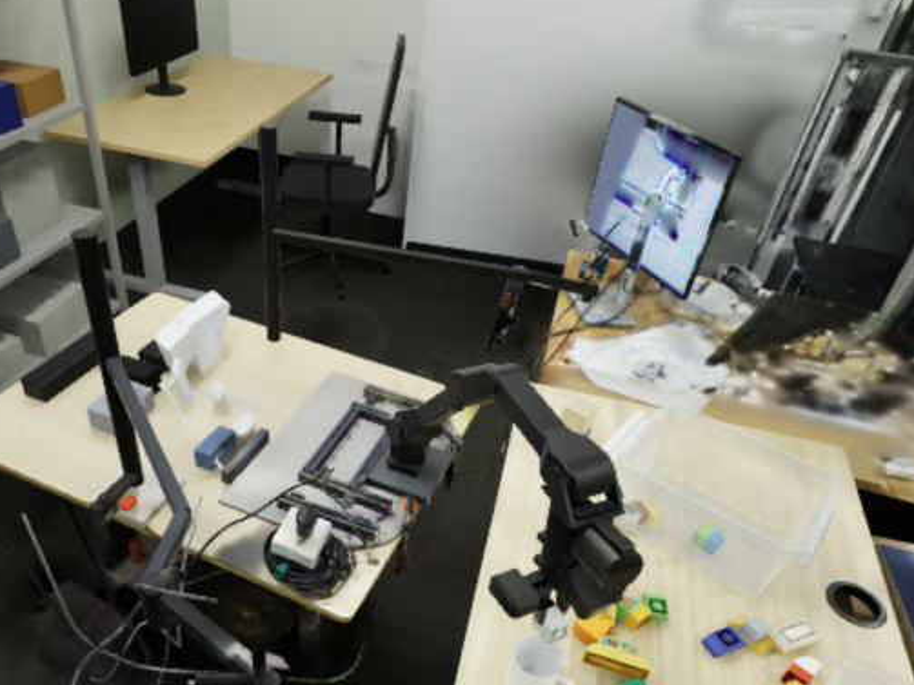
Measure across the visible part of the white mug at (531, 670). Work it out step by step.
True size: about 8.4 cm
Edges: (505, 676), (563, 663)
Apparent size = sqrt((563 - 505)^2 + (676 - 663)^2) = 59 px
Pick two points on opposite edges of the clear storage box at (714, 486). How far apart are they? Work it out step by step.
True size: about 26.7 cm
Edges: (680, 559), (741, 432)
Apparent size = sqrt((741 - 680)^2 + (559 - 432)^2) = 141 px
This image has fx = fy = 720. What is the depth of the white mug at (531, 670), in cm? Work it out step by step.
Distance = focal length * true size / apparent size = 720 * 8.4 / 59 = 102.5 cm
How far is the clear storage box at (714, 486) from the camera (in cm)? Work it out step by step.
Distance = focal length * true size / apparent size = 720 * 26.7 / 141 = 136.3 cm
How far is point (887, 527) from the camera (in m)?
2.283
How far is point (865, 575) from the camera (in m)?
1.275
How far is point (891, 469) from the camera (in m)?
1.626
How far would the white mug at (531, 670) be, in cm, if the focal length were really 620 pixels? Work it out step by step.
Distance = focal length * true size / apparent size = 620 * 8.4 / 59 = 88.3 cm
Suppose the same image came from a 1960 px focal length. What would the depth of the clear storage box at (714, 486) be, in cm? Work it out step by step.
Distance = focal length * true size / apparent size = 1960 * 26.7 / 141 = 371.1 cm
